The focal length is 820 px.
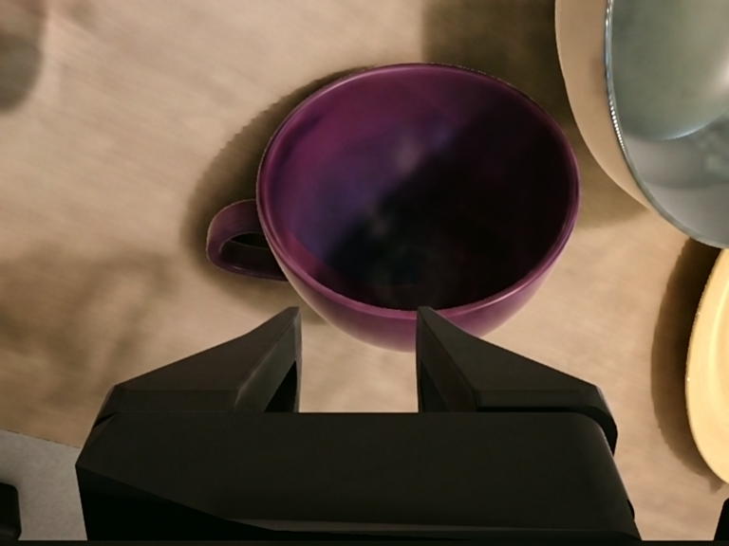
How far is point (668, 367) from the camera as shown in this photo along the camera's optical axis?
417 millimetres

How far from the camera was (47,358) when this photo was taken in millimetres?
282

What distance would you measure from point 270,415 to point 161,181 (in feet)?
0.600

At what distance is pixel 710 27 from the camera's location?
34.2cm

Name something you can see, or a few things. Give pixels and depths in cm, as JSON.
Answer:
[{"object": "purple cup", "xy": [378, 205], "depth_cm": 31.1}]

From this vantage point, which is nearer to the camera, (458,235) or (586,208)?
(458,235)

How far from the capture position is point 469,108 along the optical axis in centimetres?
28.6

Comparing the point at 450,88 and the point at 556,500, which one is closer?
the point at 556,500

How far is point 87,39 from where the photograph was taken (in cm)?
25.3

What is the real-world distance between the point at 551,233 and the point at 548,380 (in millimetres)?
150

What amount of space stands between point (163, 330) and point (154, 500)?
0.199 meters

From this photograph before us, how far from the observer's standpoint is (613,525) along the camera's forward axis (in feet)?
0.306

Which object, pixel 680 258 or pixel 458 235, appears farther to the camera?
pixel 680 258

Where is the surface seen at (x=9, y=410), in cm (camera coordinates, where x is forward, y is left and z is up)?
(28.3, 12.3, -4.8)

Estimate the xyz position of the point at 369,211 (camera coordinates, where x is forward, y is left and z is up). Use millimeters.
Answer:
(311, -2, 23)

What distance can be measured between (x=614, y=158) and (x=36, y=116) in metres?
0.184

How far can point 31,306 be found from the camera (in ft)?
0.899

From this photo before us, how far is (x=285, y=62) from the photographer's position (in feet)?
0.924
